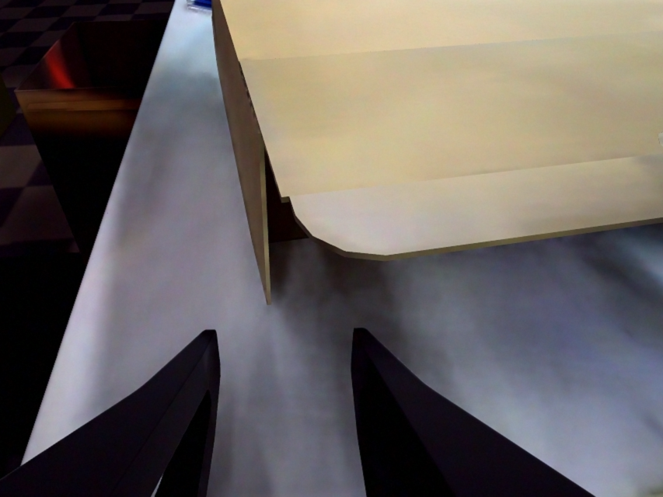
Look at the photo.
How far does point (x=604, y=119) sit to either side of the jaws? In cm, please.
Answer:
Measured sideways from the fingers, the position of point (x=604, y=119) is 8.7 cm to the right.
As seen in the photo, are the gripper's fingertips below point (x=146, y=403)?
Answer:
No.
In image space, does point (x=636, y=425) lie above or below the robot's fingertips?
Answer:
Point (x=636, y=425) appears below the robot's fingertips in the camera image.
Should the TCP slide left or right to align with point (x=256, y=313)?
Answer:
Measured against the claw, point (x=256, y=313) lies left.
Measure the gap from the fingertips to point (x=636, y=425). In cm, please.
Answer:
Straight-line range from the fingertips to point (x=636, y=425): 12.2 cm.
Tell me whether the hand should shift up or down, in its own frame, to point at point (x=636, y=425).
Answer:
In the gripper's own frame, the vertical direction toward point (x=636, y=425) is down.
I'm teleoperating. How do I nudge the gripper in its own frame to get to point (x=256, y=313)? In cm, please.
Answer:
The TCP reaches point (x=256, y=313) after a tool-frame translation of 1.2 cm to the left, 3.4 cm down and 5.9 cm forward.
